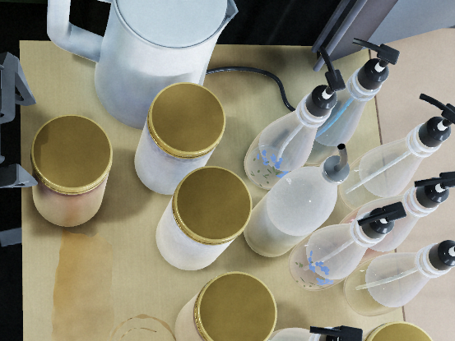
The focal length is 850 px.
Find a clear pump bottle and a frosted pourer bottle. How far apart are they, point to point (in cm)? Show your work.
Clear pump bottle: at (384, 274), depth ≈ 100.5 cm
Frosted pourer bottle: at (295, 215), depth ≈ 95.0 cm
Difference in the image plane ≈ 13.2 cm
Depth difference = 100.5 - 95.0 = 5.5 cm
Straight-line distance = √(difference in the image plane² + depth difference²) = √(13.2² + 5.5²) = 14.3 cm
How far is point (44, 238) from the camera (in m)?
1.075
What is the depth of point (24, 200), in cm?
108.3
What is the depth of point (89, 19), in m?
2.265
